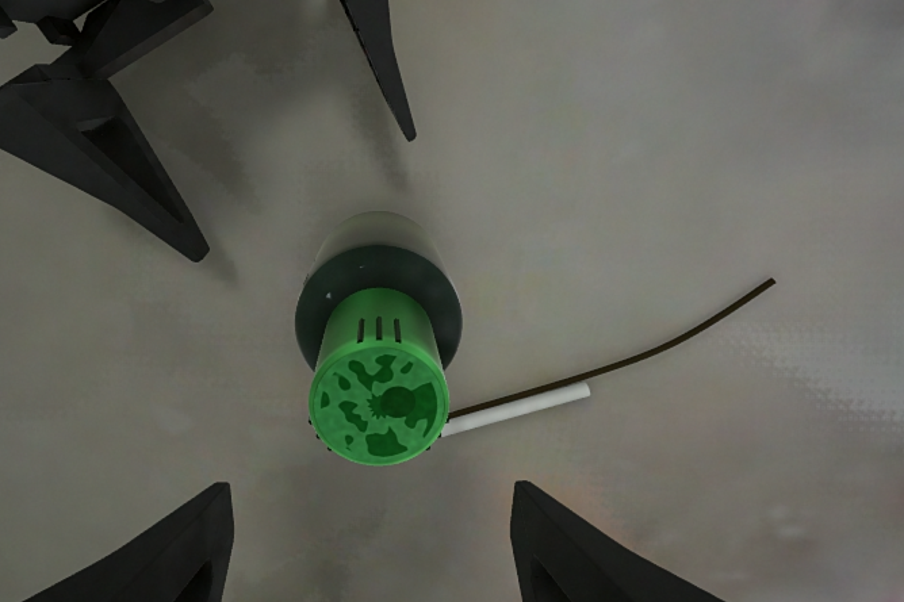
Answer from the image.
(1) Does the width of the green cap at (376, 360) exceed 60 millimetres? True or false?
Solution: false
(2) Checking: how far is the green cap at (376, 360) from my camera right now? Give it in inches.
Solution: 5.2
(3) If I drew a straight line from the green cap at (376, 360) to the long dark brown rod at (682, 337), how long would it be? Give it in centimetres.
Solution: 21.2
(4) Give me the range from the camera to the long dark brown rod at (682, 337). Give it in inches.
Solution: 10.9
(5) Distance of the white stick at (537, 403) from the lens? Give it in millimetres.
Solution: 281
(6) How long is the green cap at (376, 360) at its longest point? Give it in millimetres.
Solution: 54
